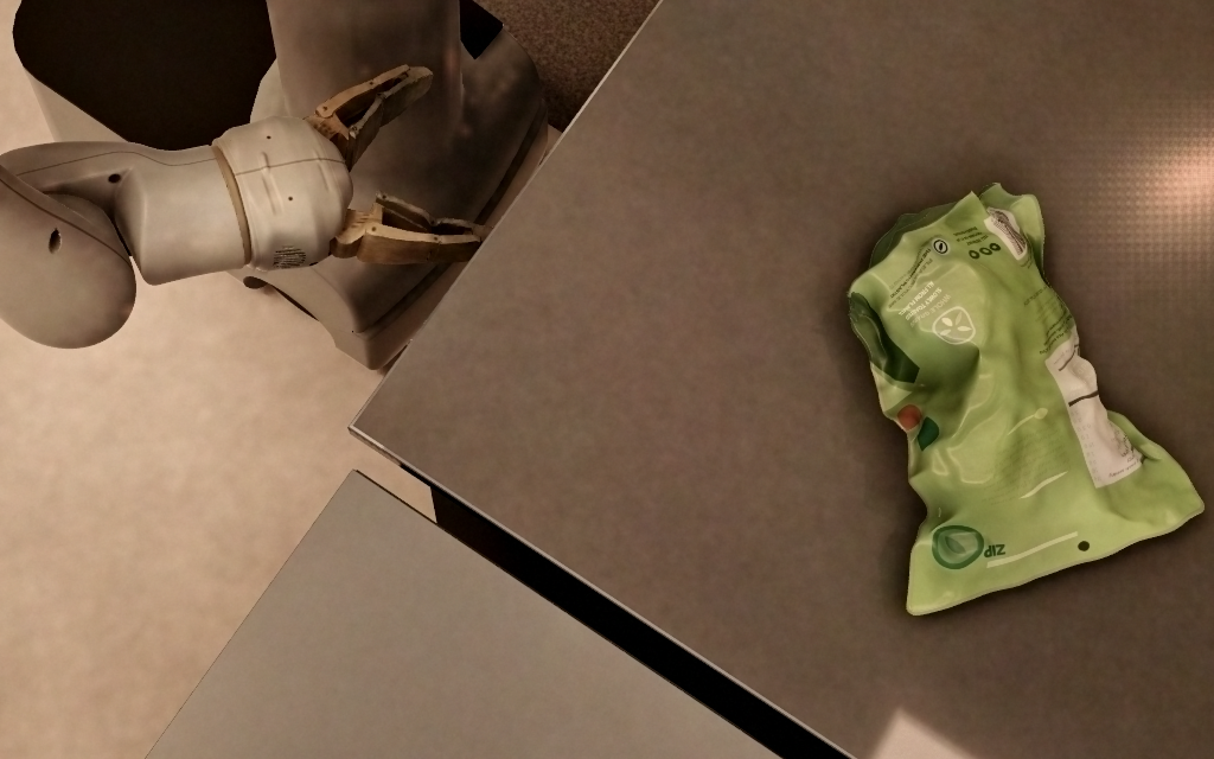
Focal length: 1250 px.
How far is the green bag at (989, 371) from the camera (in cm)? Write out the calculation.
True span: about 19.5 cm
Edge pixels: (932, 207), (1060, 570)
Span in the image = sqrt((1060 - 932)^2 + (570 - 207)^2) = 385 px
Distance = focal length * true span / span in the image = 1250 * 19.5 / 385 = 63.3 cm
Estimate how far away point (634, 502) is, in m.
0.64
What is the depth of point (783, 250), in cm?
68.5
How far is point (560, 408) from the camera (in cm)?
64.9
